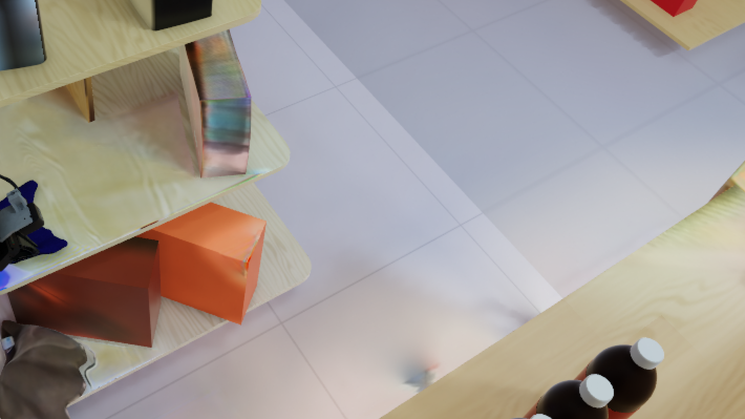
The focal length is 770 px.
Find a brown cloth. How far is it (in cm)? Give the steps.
Pixel: (36, 361)
Edges: (1, 373), (82, 377)
Span in pixels = √((82 - 1)² + (377 - 373)²) = 81 px
Real span ≈ 16.7 cm
Depth = focal length × real span / span in pixels = 770 × 16.7 / 81 = 158.8 cm
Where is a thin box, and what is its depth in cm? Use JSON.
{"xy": [205, 69], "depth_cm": 148.0}
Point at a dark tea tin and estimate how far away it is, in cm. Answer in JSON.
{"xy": [8, 34], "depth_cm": 120.5}
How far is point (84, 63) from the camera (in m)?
1.285
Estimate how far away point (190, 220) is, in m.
1.638
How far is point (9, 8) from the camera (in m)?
1.171
